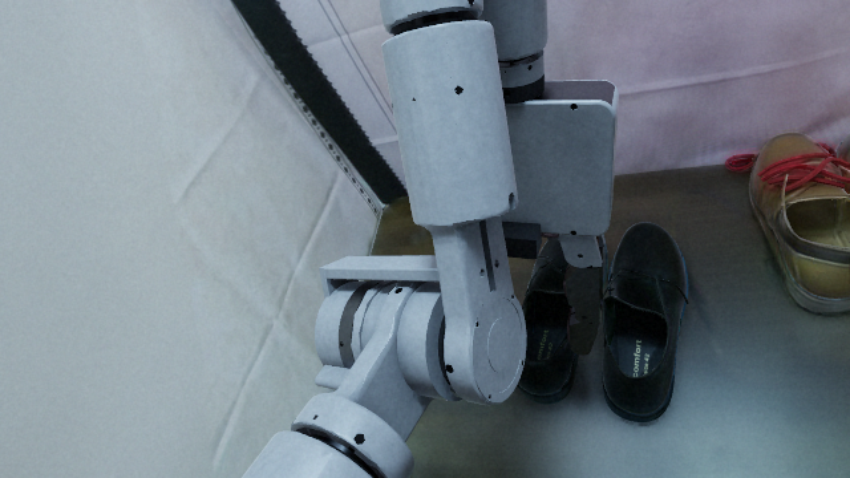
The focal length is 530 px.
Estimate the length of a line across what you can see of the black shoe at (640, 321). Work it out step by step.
Actual size ≈ 9.0 cm
Endpoints: (601, 315), (679, 327)
Size in pixels = √((679 - 601)² + (327 - 315)²) = 79 px
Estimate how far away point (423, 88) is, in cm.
31.7
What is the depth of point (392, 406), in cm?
37.1
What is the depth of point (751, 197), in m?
0.740
